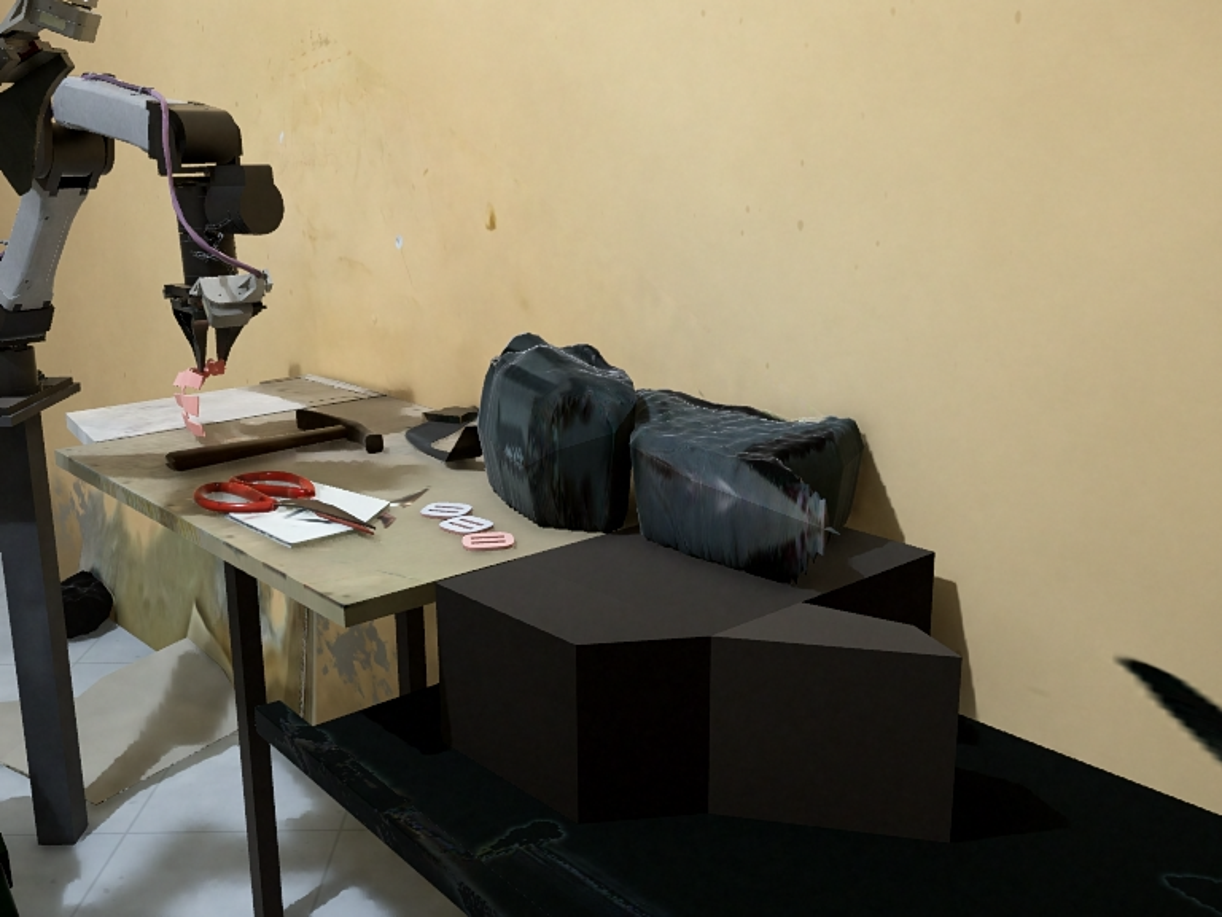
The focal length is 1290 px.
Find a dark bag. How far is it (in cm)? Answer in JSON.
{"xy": [581, 483], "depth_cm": 111.3}
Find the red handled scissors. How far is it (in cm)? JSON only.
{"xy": [330, 513], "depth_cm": 115.2}
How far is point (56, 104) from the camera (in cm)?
144.5
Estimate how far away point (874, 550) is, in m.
1.082
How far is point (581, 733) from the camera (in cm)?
90.5
